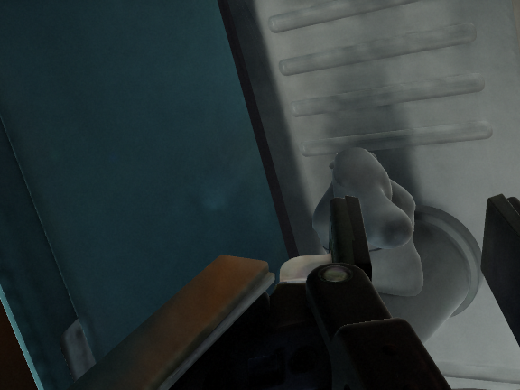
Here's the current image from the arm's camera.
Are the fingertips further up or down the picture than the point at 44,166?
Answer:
down
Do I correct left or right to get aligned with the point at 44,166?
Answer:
left
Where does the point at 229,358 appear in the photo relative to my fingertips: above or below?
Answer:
below
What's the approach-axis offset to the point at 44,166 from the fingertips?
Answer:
0.006 metres
